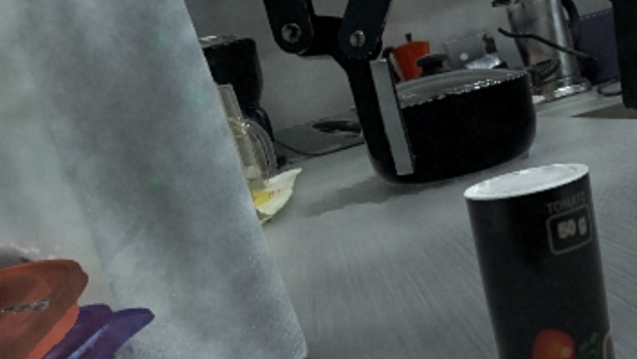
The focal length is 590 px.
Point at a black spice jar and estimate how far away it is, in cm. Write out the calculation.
Location: (536, 251)
Edge pixels: (491, 325), (607, 301)
Apparent size = √((607 − 491)² + (325 − 301)²) = 118 px
True size ≈ 3.9 cm
Depth = focal length × true size / apparent size = 590 × 3.9 / 118 = 19.5 cm
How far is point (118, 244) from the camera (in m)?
0.246
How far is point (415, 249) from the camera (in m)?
0.486
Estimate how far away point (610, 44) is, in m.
1.540
